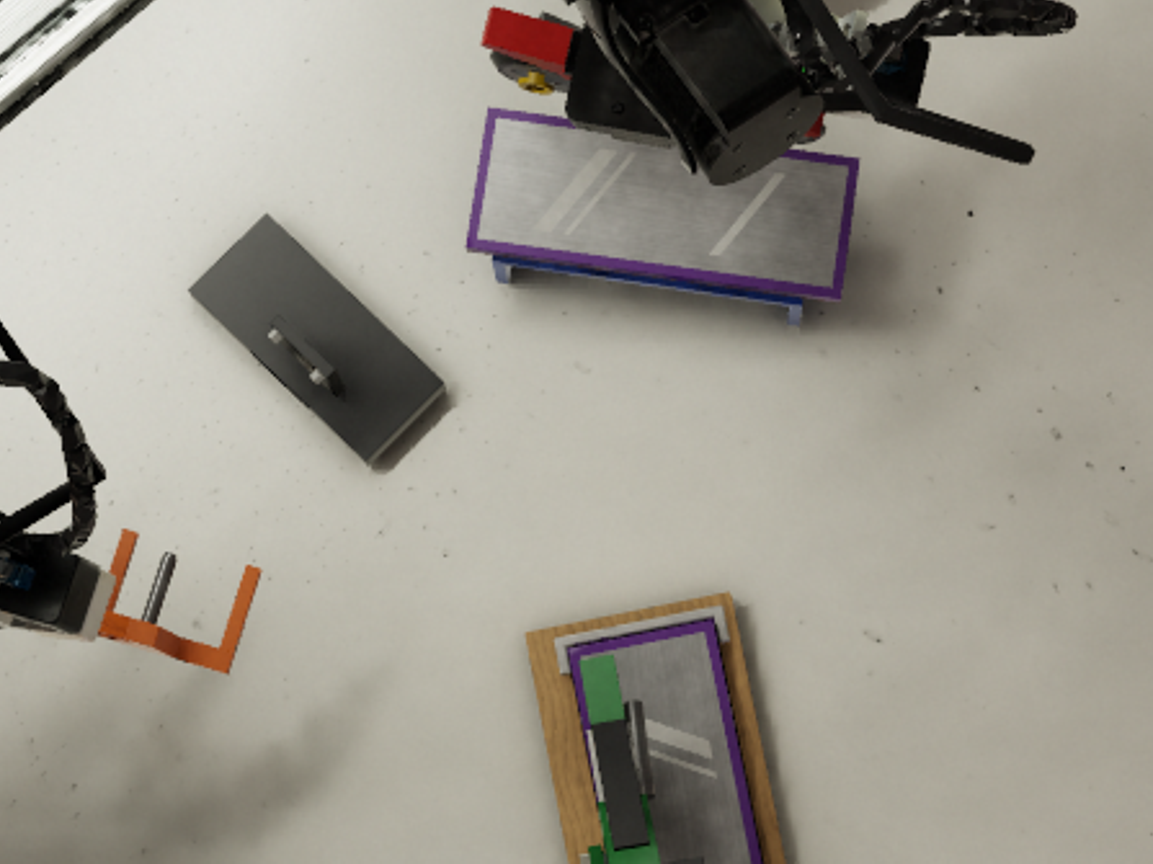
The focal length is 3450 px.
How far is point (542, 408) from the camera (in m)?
1.68
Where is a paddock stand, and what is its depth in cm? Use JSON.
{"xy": [132, 630], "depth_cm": 153.0}
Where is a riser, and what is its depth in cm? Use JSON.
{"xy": [504, 266], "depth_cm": 165.6}
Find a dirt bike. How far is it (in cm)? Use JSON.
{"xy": [620, 824], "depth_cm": 151.7}
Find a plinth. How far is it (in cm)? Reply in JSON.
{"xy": [297, 323], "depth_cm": 167.0}
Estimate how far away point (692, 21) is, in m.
1.35
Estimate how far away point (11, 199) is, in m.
1.70
